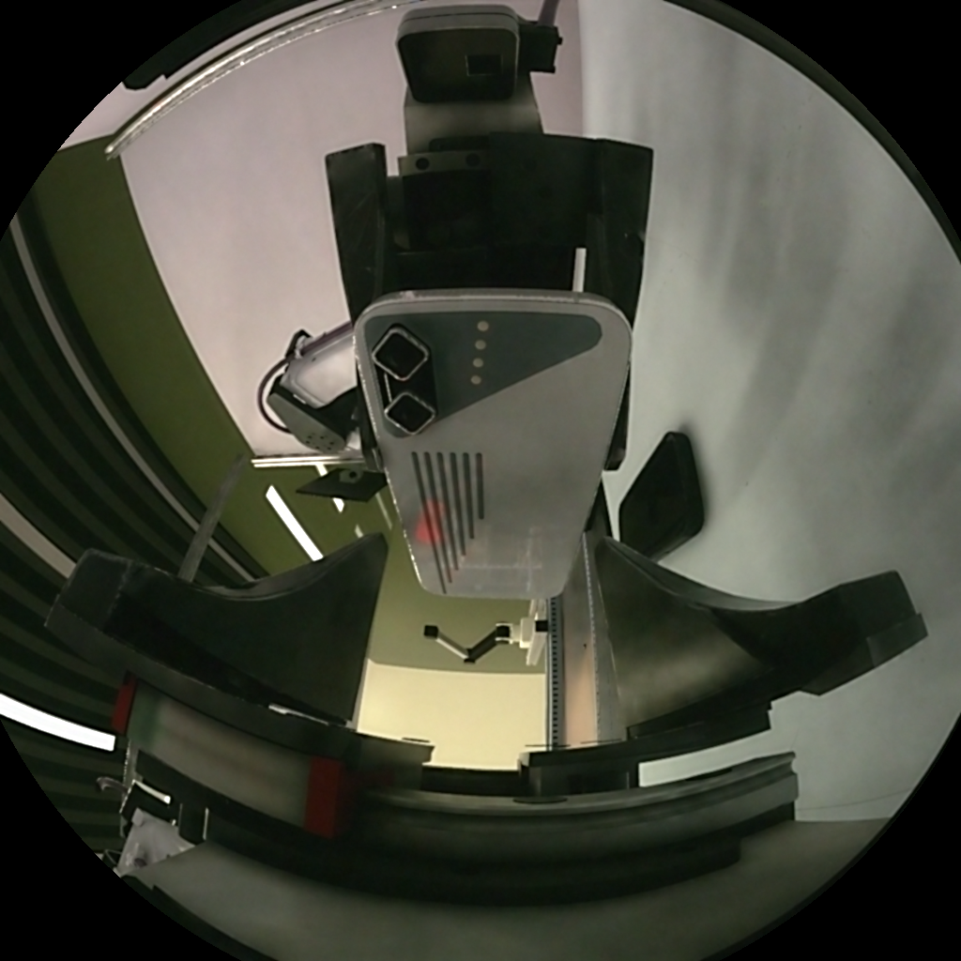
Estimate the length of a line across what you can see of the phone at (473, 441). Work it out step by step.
Physical size ~ 7.0 cm
Endpoints: (376, 439), (608, 446)
Size in pixels = sqrt((608 - 376)**2 + (446 - 439)**2) = 232 px
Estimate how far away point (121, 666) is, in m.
0.024
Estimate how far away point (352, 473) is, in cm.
101.1
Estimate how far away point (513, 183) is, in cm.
10.9
